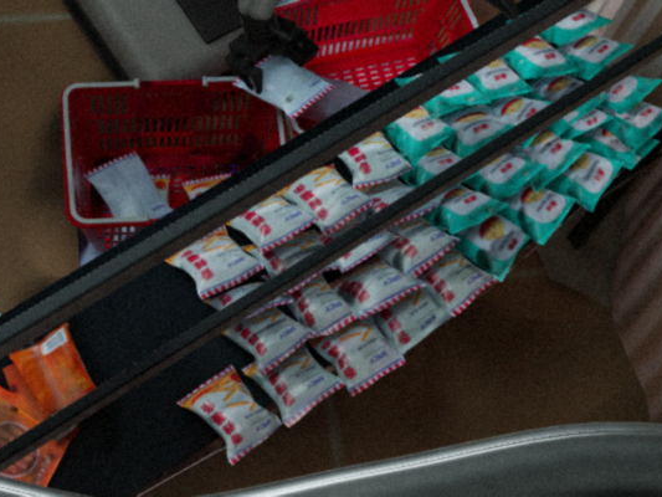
Of the red basket at pixel (92,158) and the white snack bag at pixel (357,286), which one is farther from the camera? the red basket
Which is closest to the camera between the point at (19,363) and the point at (518,22)? the point at (518,22)
Determine whether the point at (285,239) is positioned farther from the camera than the point at (191,19). no
What is the distance between the camera and the point at (230,457)? 218cm
what depth is the point at (324,185) at 234cm
What's the z-distance of the point at (321,387) from the camera? 223cm
